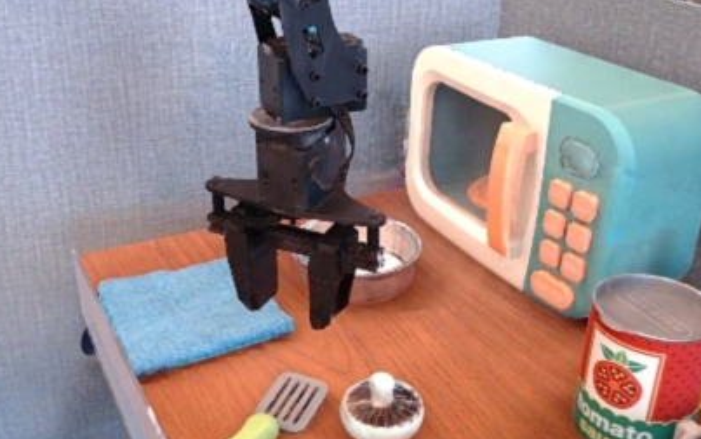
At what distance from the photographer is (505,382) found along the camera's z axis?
485 millimetres

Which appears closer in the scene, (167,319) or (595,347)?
(595,347)

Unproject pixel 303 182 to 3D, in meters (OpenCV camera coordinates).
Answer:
(-0.023, -0.018, 0.378)

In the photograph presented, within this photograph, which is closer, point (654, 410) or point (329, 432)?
point (654, 410)

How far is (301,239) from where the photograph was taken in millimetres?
401

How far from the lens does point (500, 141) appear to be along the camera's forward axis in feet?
1.769

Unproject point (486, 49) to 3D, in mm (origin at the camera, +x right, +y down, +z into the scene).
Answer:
(106, -132, 610)

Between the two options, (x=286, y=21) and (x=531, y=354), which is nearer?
(x=286, y=21)

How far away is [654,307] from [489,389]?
0.111 metres

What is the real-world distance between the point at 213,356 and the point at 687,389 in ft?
0.909

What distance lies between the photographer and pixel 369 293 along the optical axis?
0.552 meters

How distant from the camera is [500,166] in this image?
0.541 metres

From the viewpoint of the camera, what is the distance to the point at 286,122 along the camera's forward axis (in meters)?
0.364

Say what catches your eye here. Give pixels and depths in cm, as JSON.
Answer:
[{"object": "blue cloth", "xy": [157, 300], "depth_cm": 54.1}]

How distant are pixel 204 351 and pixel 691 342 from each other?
281 millimetres

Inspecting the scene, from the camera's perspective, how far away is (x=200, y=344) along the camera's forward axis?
49.7 centimetres

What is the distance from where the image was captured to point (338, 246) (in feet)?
1.263

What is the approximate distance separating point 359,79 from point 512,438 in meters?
0.220
